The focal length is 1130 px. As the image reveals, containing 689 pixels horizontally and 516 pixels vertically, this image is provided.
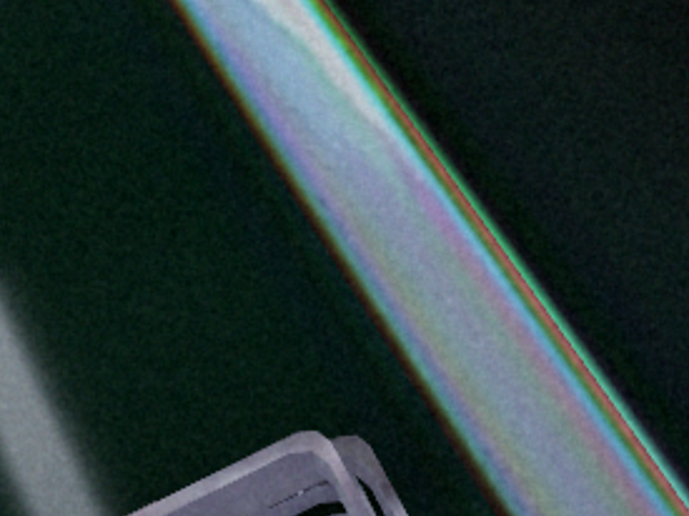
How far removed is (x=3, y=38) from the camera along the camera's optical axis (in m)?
0.331

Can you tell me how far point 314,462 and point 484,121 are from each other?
0.137 meters

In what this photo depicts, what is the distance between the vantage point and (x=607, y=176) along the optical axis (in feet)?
1.003

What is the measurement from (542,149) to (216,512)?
0.147 metres

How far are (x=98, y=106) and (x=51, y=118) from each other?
0.013 meters

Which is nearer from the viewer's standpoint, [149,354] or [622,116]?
[149,354]

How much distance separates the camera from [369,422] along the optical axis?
268 mm

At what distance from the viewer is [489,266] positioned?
0.288m

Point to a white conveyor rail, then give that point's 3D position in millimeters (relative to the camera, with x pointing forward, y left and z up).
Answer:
(542, 442), at (263, -47, -44)

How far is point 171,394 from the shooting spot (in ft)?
0.898

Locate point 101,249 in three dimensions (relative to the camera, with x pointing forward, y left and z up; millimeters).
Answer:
(295, 60, 2)

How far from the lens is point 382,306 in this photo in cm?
28.3

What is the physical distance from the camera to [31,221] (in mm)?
300

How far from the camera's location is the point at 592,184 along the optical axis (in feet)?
1.000

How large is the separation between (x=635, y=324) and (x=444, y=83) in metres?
0.091

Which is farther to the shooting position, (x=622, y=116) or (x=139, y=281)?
(x=622, y=116)

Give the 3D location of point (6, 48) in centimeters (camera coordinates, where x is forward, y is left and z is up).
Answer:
(32.9, 9.2, 5.7)
